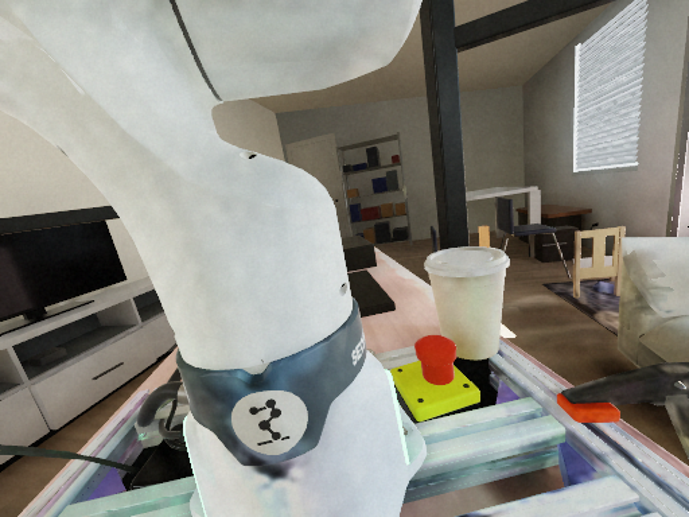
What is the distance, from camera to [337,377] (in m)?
0.14

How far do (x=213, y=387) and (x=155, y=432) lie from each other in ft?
0.99

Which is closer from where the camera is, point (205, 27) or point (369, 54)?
point (205, 27)

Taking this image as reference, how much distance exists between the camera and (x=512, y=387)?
283 millimetres

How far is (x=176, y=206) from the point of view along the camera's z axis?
0.11 metres

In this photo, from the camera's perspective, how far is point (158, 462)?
10.35 inches

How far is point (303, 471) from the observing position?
0.460 feet

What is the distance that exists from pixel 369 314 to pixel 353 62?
0.47 metres

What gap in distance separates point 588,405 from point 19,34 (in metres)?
0.40

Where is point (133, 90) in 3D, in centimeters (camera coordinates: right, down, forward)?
(-8.1, -6.5, 10.2)

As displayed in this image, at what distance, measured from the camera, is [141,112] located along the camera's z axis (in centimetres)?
10.2

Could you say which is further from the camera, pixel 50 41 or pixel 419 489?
pixel 419 489

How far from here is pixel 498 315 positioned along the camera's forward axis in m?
0.29

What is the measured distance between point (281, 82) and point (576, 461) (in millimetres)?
344

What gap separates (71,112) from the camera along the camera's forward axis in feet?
0.33

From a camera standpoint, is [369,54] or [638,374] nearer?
[369,54]

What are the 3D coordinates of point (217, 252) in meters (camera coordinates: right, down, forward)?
(-0.055, -0.003, 0.113)
